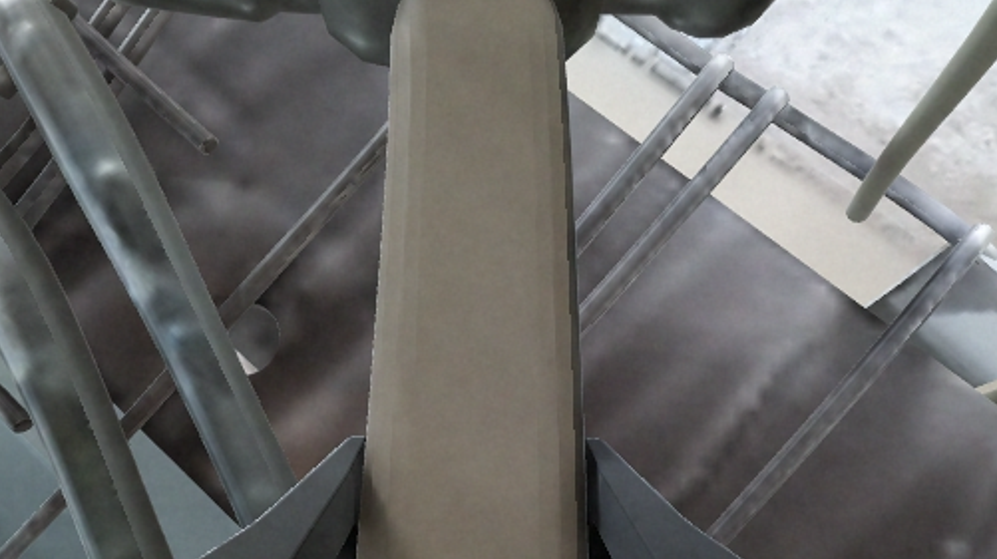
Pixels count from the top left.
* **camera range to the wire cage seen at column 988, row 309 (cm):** 17
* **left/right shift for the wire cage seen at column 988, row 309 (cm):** 13 to the right
